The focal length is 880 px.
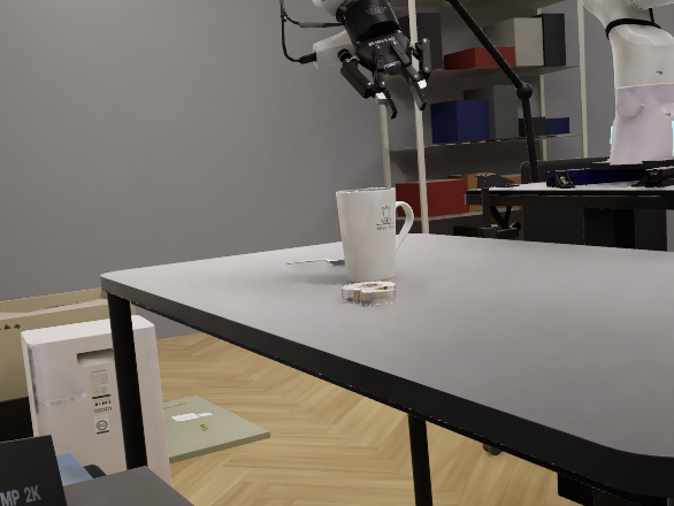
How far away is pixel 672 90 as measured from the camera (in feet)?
5.22

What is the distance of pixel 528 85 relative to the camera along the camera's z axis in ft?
6.53

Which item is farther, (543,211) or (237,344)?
(543,211)

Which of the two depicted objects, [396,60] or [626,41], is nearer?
[396,60]

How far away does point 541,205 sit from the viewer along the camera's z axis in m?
1.68

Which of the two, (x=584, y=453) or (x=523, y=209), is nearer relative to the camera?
(x=584, y=453)

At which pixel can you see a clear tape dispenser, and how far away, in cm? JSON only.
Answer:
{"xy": [367, 289], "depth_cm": 108.2}

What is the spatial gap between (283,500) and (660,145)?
1409mm

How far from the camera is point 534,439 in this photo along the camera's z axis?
57.3 centimetres

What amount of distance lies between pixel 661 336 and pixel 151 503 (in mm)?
494

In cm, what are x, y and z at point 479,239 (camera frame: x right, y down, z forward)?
(27.2, -2.5, 169.0)

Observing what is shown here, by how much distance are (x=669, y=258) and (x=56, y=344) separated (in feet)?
5.45

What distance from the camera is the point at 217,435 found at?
117.04 inches

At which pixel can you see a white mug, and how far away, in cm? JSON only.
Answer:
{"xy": [372, 238], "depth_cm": 123.8}

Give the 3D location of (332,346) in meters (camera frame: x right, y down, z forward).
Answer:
(-0.004, 0.090, 0.845)

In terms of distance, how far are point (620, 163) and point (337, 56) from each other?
23.05 inches

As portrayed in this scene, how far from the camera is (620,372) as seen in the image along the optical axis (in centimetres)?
67.6

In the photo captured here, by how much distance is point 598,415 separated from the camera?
1.884 feet

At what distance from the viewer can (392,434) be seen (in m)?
2.91
